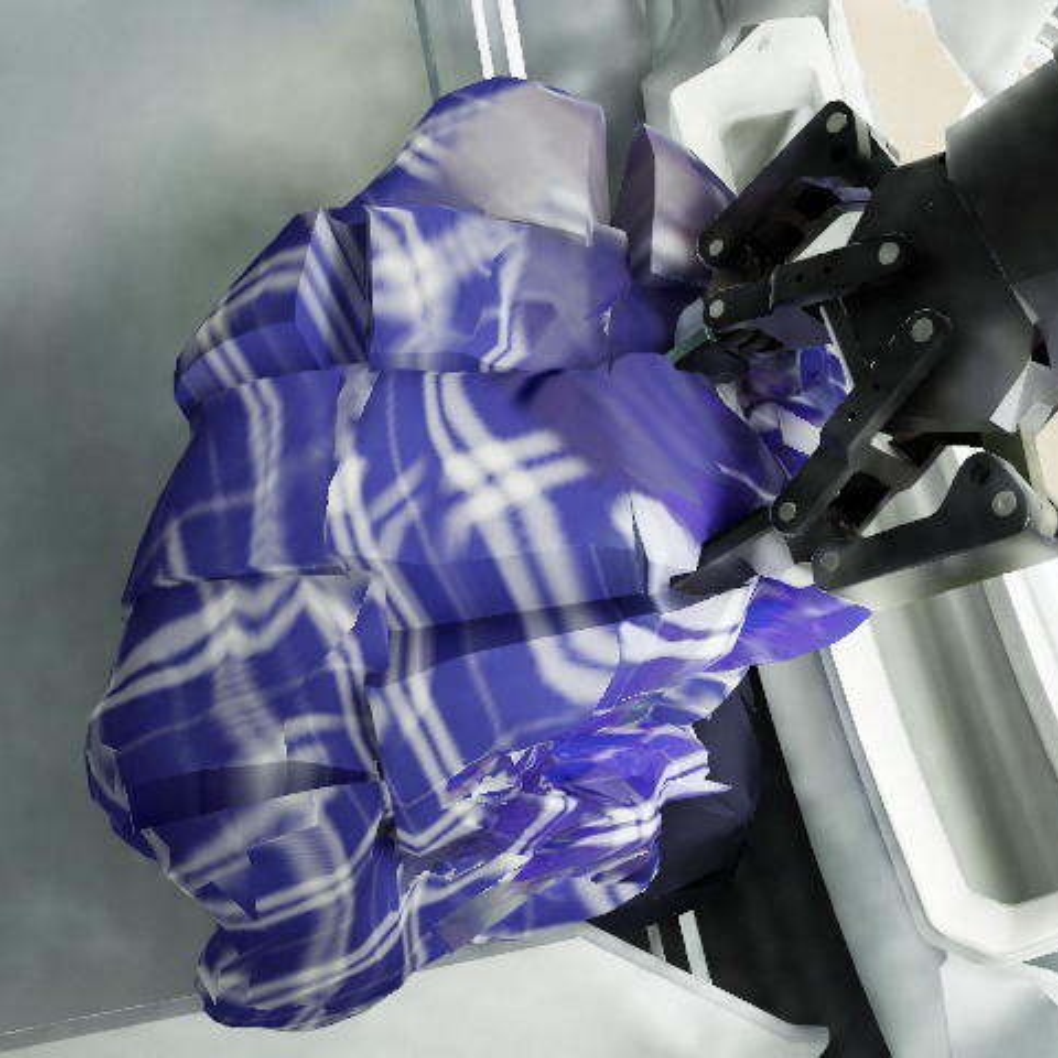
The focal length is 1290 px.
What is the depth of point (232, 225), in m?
0.605
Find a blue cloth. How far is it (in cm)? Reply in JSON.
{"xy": [333, 567], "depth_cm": 33.4}
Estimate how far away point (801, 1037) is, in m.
0.449
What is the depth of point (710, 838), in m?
0.448
